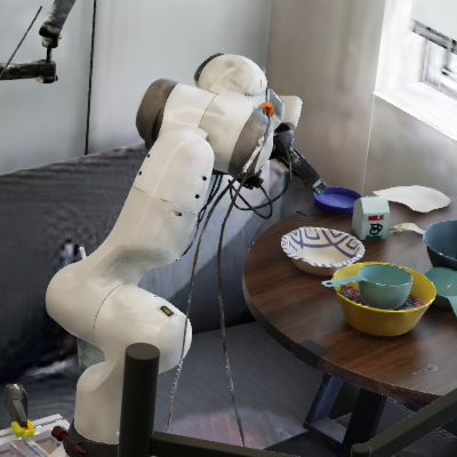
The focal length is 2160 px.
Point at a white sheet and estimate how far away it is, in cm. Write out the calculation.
Location: (403, 195)
Edge pixels: (380, 190), (448, 204)
Size in the image = √((448 − 380)² + (204 − 190)²) = 69 px
Physical size ≈ 13.7 cm
Depth = focal length × physical size / size in the image = 2160 × 13.7 / 69 = 428.9 cm
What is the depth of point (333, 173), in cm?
521.5
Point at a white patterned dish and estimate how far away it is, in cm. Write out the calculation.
Location: (336, 246)
Edge pixels: (285, 251), (364, 251)
Size in the image = 364 − 285 = 79 px
Physical size ≈ 14.1 cm
Depth = focal length × physical size / size in the image = 2160 × 14.1 / 79 = 385.5 cm
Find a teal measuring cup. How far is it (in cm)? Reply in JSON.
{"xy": [395, 288], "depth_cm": 355.9}
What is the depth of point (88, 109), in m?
5.069
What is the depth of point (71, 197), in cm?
474.3
